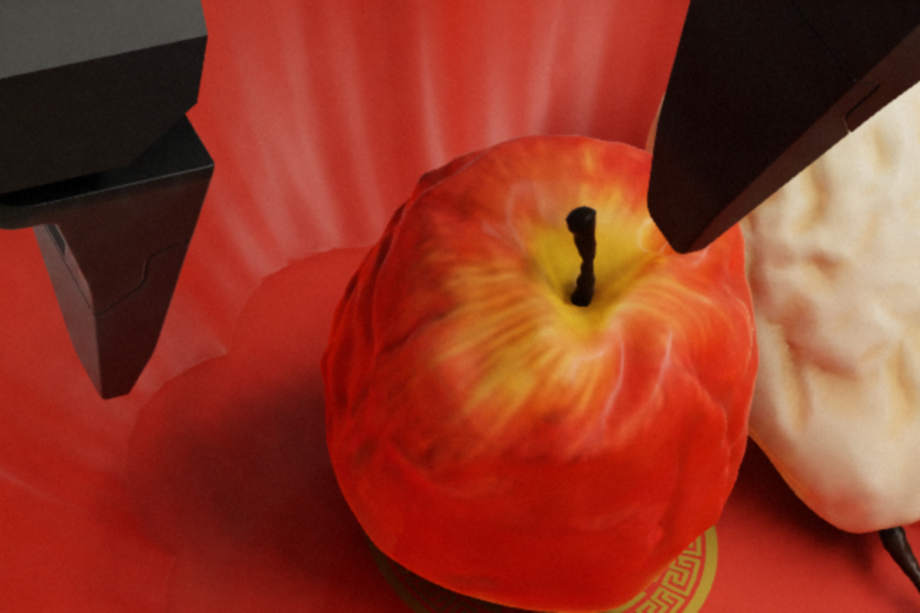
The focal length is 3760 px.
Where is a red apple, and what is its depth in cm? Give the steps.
Pixel: (499, 295)
Edge pixels: (499, 604), (578, 134)
Apparent span = √((578 − 499)² + (604 − 134)²) = 477 px
Actual span ≈ 7.4 cm
Distance = focal length × actual span / apparent span = 3760 × 7.4 / 477 = 58.3 cm
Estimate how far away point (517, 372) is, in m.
0.56
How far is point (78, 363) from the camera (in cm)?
62.6
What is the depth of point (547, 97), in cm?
68.1
